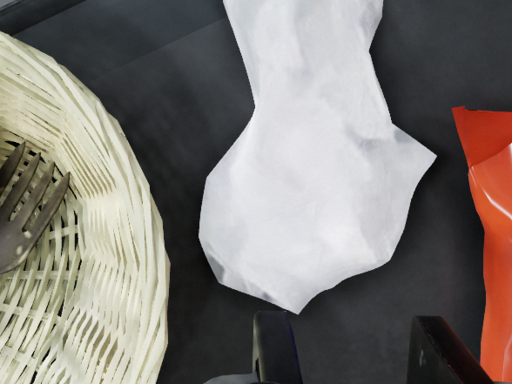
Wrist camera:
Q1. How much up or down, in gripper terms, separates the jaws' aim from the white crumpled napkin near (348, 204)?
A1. The white crumpled napkin near (348, 204) is 1.5 cm up.

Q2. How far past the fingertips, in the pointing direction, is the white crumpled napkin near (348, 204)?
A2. About 7.5 cm along the axis.

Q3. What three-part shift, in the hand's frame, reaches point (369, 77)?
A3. That's 2.2 cm right, 5.6 cm up and 8.5 cm forward.

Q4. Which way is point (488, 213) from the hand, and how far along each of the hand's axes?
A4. Looks like 6.0 cm right, 1.2 cm up and 7.5 cm forward.

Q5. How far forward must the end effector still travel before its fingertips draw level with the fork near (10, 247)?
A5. 9.5 cm along the approach axis.

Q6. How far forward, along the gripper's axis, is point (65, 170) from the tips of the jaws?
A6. Around 9.6 cm to go.

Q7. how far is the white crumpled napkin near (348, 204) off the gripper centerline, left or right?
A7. It comes to 1.4 cm right.

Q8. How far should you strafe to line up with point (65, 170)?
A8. Should be 8.2 cm left.

